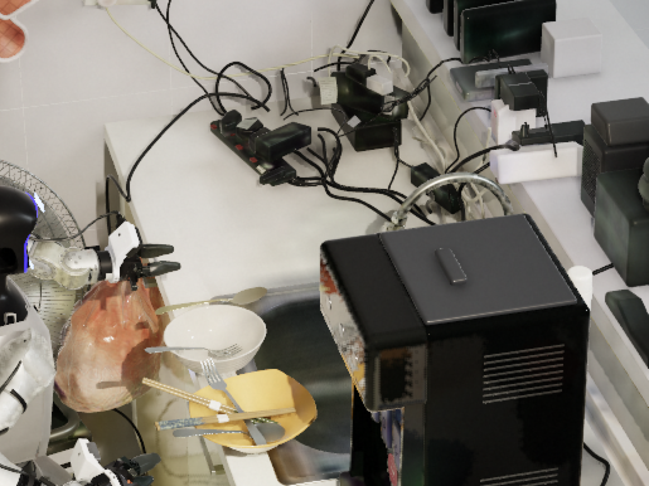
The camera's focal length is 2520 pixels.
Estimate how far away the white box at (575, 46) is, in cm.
467.4
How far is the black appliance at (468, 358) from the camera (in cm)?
353.8
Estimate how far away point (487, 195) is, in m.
4.547
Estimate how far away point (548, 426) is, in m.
3.584
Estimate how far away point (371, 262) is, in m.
3.612
